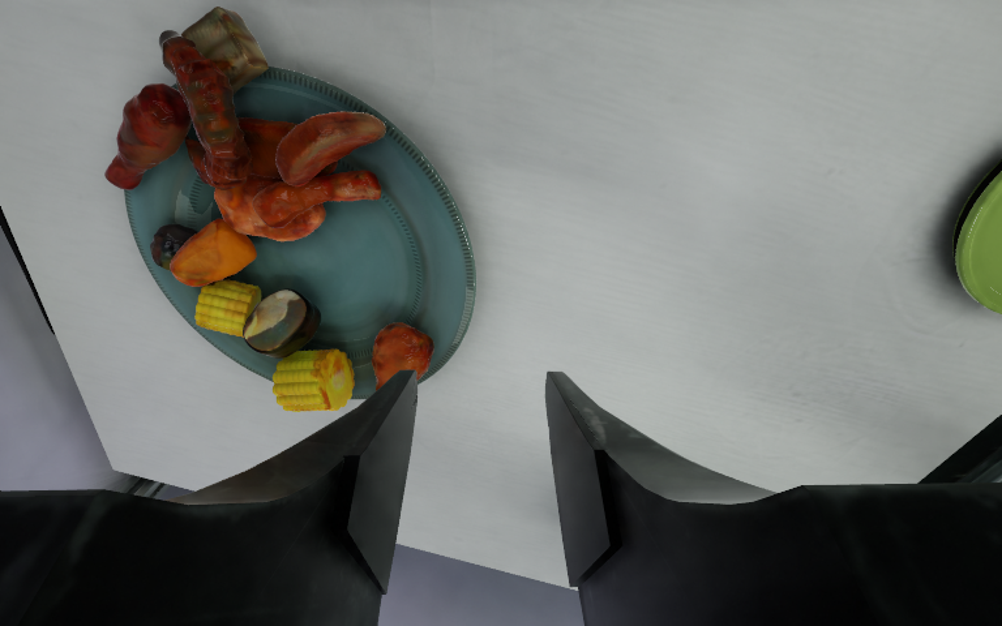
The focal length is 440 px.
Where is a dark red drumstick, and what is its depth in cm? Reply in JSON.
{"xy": [142, 141], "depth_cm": 23.1}
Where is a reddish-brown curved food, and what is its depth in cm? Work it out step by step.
Pixel: (333, 137)
Edges: (278, 168), (368, 113)
Span in the image = sqrt((368 - 278)^2 + (168 - 113)^2) = 105 px
Physical span: about 5.1 cm
Depth = focal length * physical span / span in the image = 440 * 5.1 / 105 = 21.4 cm
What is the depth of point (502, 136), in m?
0.245
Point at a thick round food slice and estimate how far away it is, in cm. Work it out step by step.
Pixel: (286, 309)
Edges: (255, 350), (307, 298)
Span in the image = sqrt((307 - 255)^2 + (350 - 298)^2) = 74 px
Physical span: about 4.6 cm
Depth = focal length * physical span / span in the image = 440 * 4.6 / 74 = 27.4 cm
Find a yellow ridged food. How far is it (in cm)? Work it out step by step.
Pixel: (299, 372)
Edges: (312, 350), (314, 410)
Span in the image = sqrt((314 - 312)^2 + (410 - 350)^2) = 60 px
Physical span: about 4.0 cm
Depth = focal length * physical span / span in the image = 440 * 4.0 / 60 = 29.3 cm
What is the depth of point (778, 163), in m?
0.234
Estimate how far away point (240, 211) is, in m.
0.257
